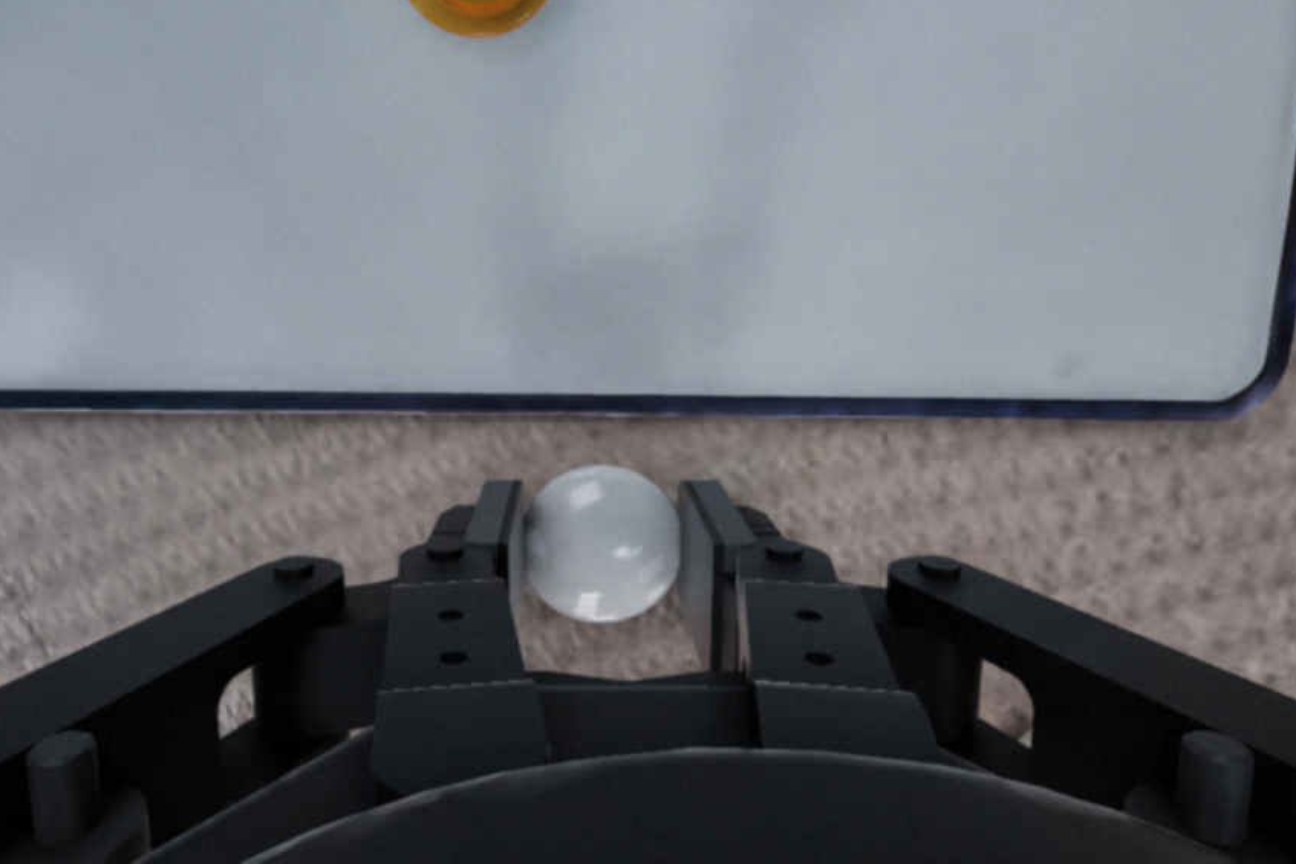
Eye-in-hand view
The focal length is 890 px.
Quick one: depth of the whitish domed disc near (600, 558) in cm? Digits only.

15.5

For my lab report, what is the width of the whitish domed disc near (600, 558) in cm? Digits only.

2.8

